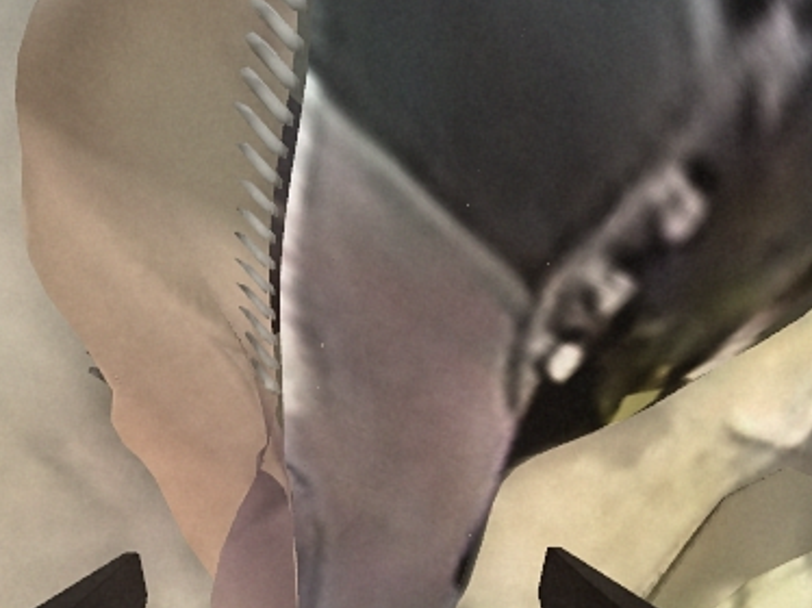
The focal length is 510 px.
Looking through the wrist camera, do I go up or down to face pixel (389, 5) head-on? Return JSON.
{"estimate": "up"}
The gripper should point straight at pixel (750, 174). How far must it move in each in-plane direction? (in cm) Return JSON. Use signs: + is left and down.
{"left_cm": -8.8, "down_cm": -8.1}
I'd like the distance from the camera to pixel (389, 5). (in cm) Return JSON.
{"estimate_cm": 8.0}
Looking down from my wrist, is pixel (435, 552) off to my left? Return JSON.
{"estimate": false}
Is pixel (389, 5) left or right of the gripper, and by how much? (in cm) Return JSON. Use signs: + is left.
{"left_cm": -0.9}
Report the distance pixel (435, 552) lies ahead of the fingertips along the gripper's heading. (in cm) Return JSON.
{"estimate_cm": 1.6}
What is the remaining forward travel for the fingers to reach pixel (750, 174)? (in cm) Return JSON.
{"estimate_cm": 2.8}
